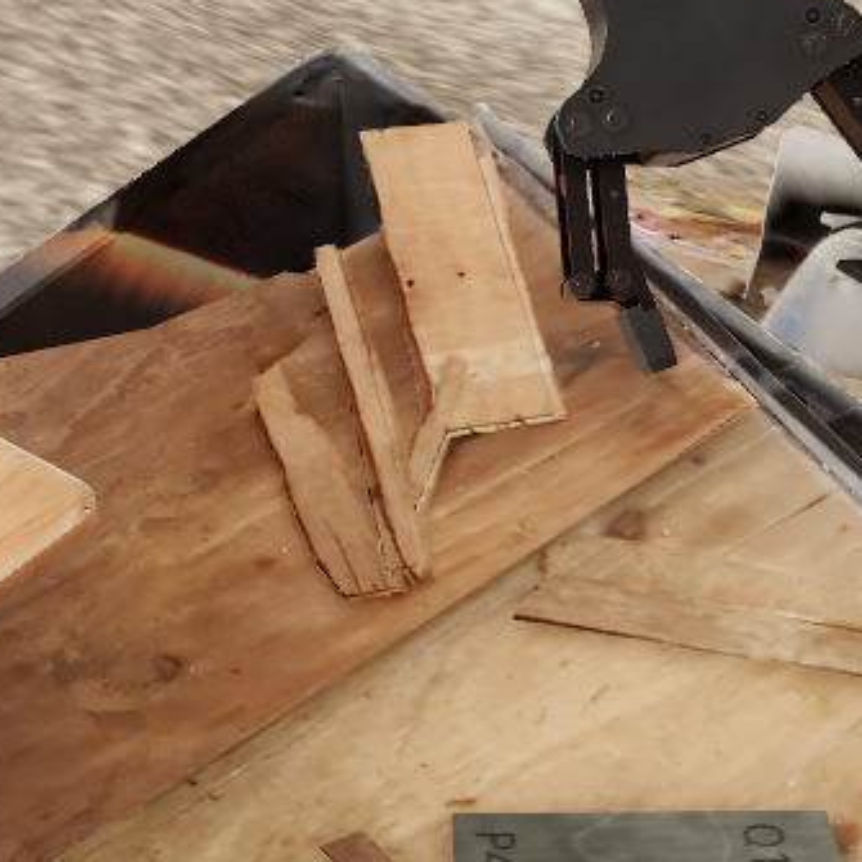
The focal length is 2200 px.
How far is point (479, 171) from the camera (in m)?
0.814
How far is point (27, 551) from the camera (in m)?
0.426
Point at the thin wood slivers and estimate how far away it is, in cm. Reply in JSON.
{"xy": [356, 577], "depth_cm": 70.0}
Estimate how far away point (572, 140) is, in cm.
58.9
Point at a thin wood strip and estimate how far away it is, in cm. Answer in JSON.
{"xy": [580, 611], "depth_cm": 69.4}
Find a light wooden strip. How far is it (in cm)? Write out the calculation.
Location: (490, 343)
Endpoints: (394, 288), (506, 262)
Span in pixels = √((506 - 394)² + (288 - 262)²) = 115 px
Actual span ≈ 4.2 cm
Distance = focal length × actual span / span in pixels = 2200 × 4.2 / 115 = 80.3 cm
